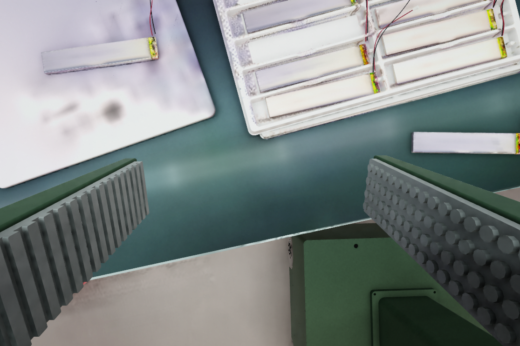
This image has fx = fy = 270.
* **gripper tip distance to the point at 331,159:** 220 millimeters
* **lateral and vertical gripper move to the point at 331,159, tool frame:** right 94 millimeters and down 33 millimeters
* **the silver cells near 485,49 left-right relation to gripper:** right
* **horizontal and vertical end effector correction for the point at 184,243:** left 78 millimeters and down 126 millimeters
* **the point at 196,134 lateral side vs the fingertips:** left
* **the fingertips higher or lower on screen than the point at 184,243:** higher
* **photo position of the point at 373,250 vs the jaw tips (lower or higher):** lower
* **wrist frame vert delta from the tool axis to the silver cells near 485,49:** up 87 millimeters
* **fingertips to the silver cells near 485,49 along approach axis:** 219 millimeters
